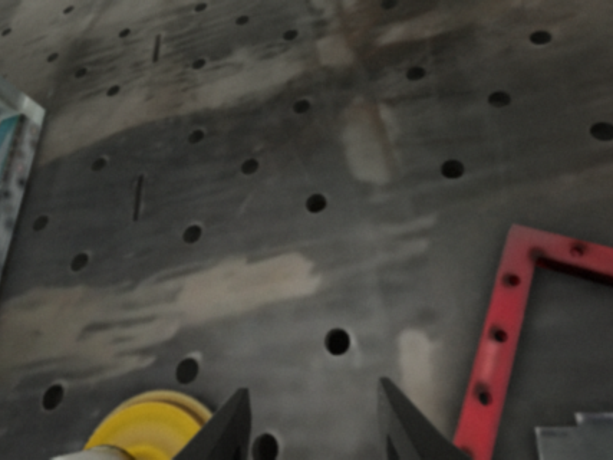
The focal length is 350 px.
(1) I need to know if the spot at pixel [104, 49] is closer than 19 cm to the camera. Yes or no?
Solution: no
(2) How far is the spot at pixel [170, 62] from me, looking through this camera? Give it in centimetres. No need to be exact.
Solution: 39 cm
(3) Does the spot at pixel [127, 388] or the spot at pixel [230, 184] sit farther from the camera?
Solution: the spot at pixel [230, 184]
(4) Guess how far the spot at pixel [516, 194] is from the lens. Give it in centimetres. No need to be exact.
Solution: 22 cm
(5) Determine whether the spot at pixel [241, 120] is located at a distance greater than 60 cm from the camera. Yes or no?
Solution: no
(6) How far is the spot at pixel [517, 9] from me, looking through this camera? Give it in centimetres. No need to be exact.
Solution: 29 cm
(7) I want to know how far the spot at pixel [516, 194] is from the spot at pixel [241, 120]. Give it in centimetres. No need to be exact.
Solution: 23 cm
